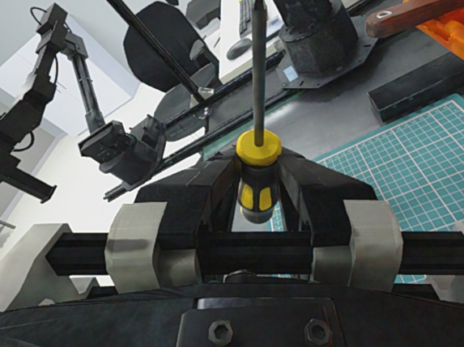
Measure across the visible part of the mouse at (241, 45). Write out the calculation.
True size ≈ 9.1 cm
Edge pixels: (228, 59), (249, 38)
Apparent size = √((249 − 228)² + (59 − 38)²) = 30 px
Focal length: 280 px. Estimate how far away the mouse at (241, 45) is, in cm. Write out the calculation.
Depth = focal length × true size ÷ apparent size = 280 × 9.1 ÷ 30 = 84.9 cm
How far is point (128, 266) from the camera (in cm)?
7.3
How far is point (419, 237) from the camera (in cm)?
8.9
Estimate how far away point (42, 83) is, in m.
0.464
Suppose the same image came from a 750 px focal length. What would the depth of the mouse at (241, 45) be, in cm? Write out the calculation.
Depth = focal length × true size ÷ apparent size = 750 × 9.1 ÷ 30 = 227.5 cm
